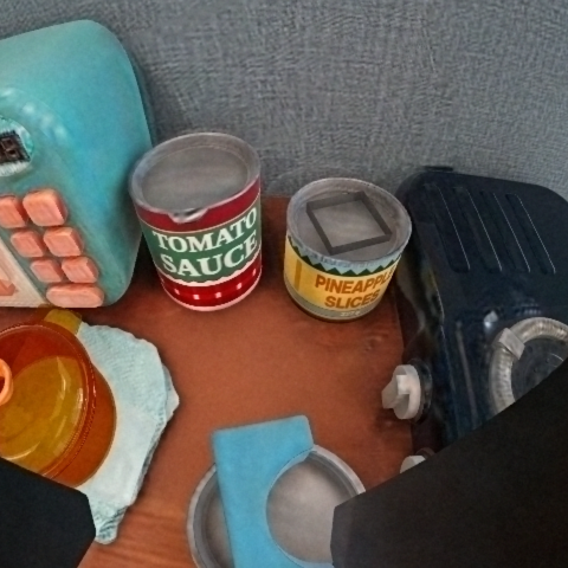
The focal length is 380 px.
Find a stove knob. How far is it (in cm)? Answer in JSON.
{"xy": [404, 389], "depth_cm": 17.2}
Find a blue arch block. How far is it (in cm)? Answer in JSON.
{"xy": [277, 444], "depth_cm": 10.8}
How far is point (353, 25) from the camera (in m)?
0.183
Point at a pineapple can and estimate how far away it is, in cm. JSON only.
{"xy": [331, 295], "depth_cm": 20.4}
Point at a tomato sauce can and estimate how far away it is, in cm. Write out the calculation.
Location: (206, 278)
Edges: (152, 259), (261, 236)
Apparent size = √((261 − 152)² + (259 − 236)²) = 111 px
Physical size ≈ 6.2 cm
Distance = focal length × physical size ÷ apparent size = 380 × 6.2 ÷ 111 = 21.2 cm
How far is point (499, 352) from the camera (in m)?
0.163
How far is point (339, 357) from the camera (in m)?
0.215
